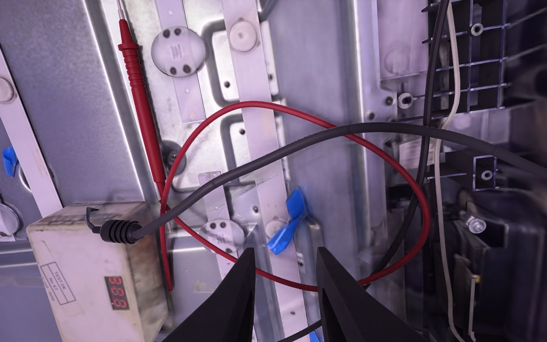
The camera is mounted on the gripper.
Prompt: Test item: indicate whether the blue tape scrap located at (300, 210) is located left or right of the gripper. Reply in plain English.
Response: Right.

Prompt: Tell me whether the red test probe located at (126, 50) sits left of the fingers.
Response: Yes.

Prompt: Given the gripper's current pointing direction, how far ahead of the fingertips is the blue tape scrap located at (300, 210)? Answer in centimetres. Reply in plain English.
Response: Approx. 4.8 cm.

